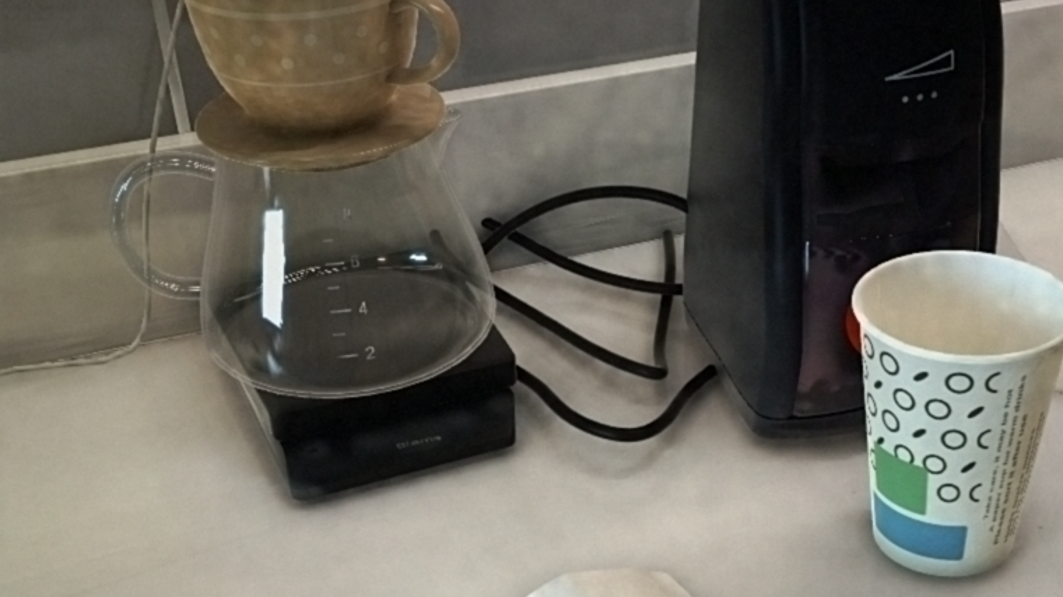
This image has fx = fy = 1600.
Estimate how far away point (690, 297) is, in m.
0.820
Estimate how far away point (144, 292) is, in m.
0.822
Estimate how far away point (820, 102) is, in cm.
67.2
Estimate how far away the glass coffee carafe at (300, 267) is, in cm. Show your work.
Actual span ≈ 15.1 cm
Edges: (154, 291), (478, 238)
Apparent span = sqrt((478 - 154)^2 + (291 - 238)^2) = 328 px
Depth = focal length * actual span / apparent span = 1600 * 15.1 / 328 = 73.7 cm
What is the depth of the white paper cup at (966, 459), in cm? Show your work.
Actual span ≈ 13.5 cm
Edges: (966, 252), (966, 576)
Apparent span = 576 - 252 = 324 px
Depth = focal length * actual span / apparent span = 1600 * 13.5 / 324 = 66.7 cm
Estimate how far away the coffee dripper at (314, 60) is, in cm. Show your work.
Actual span ≈ 10.6 cm
Edges: (211, 69), (458, 49)
Apparent span = sqrt((458 - 211)^2 + (69 - 49)^2) = 248 px
Depth = focal length * actual span / apparent span = 1600 * 10.6 / 248 = 68.4 cm
